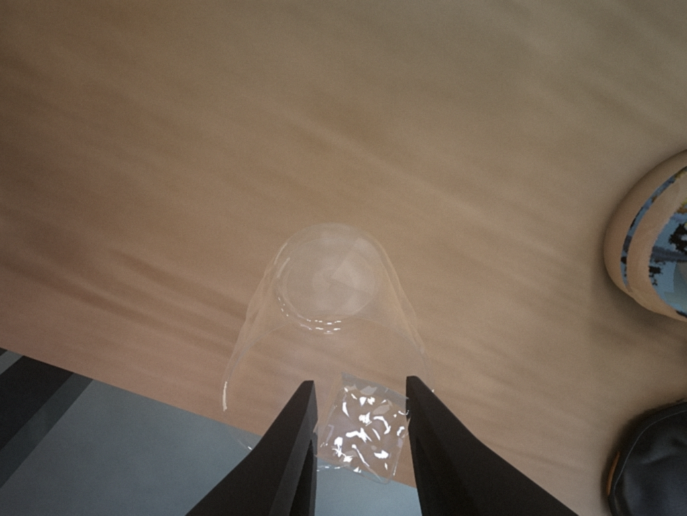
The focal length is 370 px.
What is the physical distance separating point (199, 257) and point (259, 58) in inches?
3.92

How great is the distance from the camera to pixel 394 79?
0.521 feet

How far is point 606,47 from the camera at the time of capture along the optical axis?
0.155 m

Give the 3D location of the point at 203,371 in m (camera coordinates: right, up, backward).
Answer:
(-0.084, -0.068, -0.221)

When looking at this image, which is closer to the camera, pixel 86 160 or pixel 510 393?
pixel 86 160

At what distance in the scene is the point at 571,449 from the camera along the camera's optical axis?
0.255 meters

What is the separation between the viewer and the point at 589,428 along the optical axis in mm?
247

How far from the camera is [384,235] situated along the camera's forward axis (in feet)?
0.617

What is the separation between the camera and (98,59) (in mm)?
154

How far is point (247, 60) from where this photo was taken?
155 millimetres

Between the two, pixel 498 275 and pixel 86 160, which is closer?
pixel 86 160

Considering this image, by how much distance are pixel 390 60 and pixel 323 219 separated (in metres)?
0.077

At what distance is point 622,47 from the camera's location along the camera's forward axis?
155mm

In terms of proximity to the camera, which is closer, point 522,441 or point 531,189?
point 531,189

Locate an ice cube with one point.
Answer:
(370, 447)

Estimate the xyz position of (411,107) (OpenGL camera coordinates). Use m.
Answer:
(0.030, 0.067, -0.164)

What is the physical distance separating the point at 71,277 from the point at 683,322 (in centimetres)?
34.3

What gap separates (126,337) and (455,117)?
0.211m
